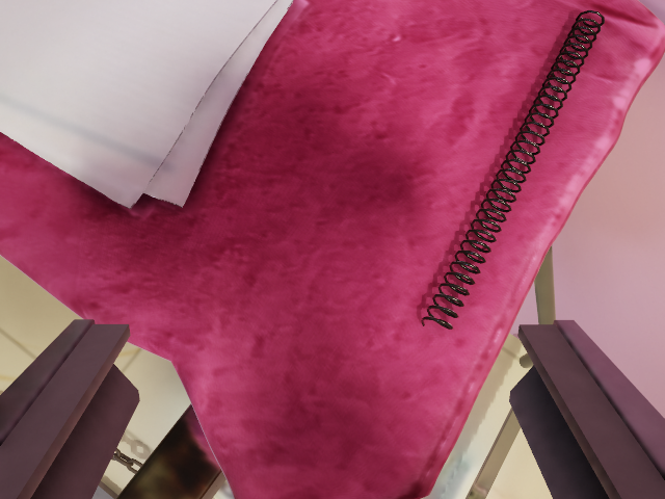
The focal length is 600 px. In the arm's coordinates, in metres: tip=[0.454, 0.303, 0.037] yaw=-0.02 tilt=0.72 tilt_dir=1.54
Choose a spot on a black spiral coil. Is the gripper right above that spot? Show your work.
Black spiral coil: pixel (450, 313)
Where the gripper would land: (327, 386)
Offset right in the picture ≈ 0.055 m
Offset up in the picture ≈ 0.030 m
Picture right, in the arm's axes = (cos(yaw), sin(yaw)) = (cos(-0.02), sin(-0.02)) = (1.000, -0.020)
Picture up, in the arm's axes = (-sin(yaw), cos(yaw)) = (0.020, 1.000)
Move = offset right · picture right + offset up · picture up = 0.055 · (1.000, -0.020) + 0.030 · (0.020, 1.000) = (0.056, 0.029) m
Target = tip + move = (0.454, 0.303) + (0.056, 0.029) = (0.510, 0.332) m
Length of the move = √(0.056² + 0.029²) = 0.063 m
Lined up (within 0.02 m)? 0.063 ≥ 0.02, so no
